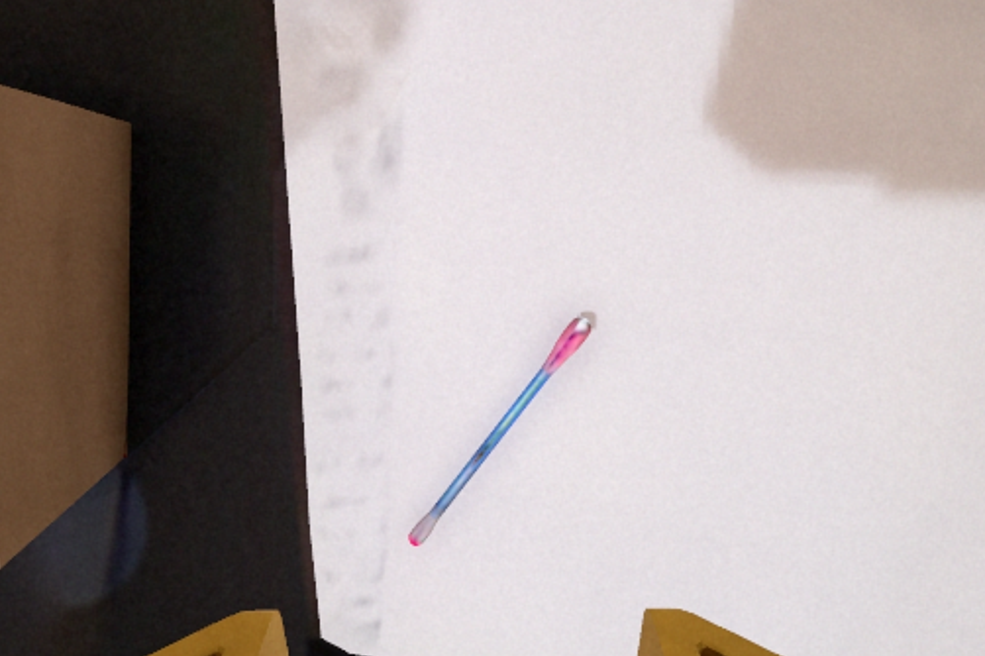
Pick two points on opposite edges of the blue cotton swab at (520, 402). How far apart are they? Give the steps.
Real size ≈ 7.9 cm
Edges: (410, 540), (586, 320)
Apparent size = √((586 − 410)² + (540 − 320)²) = 282 px
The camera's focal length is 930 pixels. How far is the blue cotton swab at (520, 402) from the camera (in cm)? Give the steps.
Distance = focal length × real size / apparent size = 930 × 7.9 / 282 = 26.1 cm
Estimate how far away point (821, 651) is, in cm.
26.7
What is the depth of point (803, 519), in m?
0.260
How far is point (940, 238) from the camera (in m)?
0.244
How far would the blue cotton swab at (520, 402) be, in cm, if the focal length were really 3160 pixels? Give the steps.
Distance = focal length × real size / apparent size = 3160 × 7.9 / 282 = 88.5 cm
